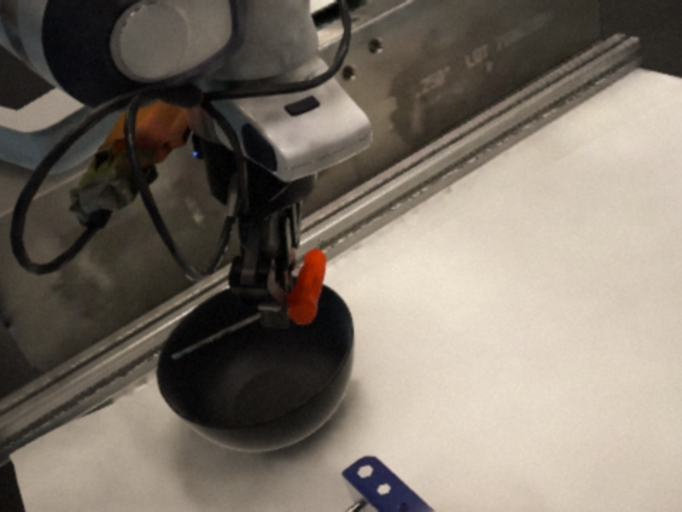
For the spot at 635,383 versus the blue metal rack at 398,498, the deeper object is the spot at 635,383.
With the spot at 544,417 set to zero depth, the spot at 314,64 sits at -14.8 centimetres.
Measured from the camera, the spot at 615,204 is 87.5 centimetres away.
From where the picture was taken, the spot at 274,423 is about 67.2 centimetres away.
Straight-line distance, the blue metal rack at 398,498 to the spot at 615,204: 44.7 centimetres.
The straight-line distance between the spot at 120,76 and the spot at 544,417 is 42.5 centimetres.
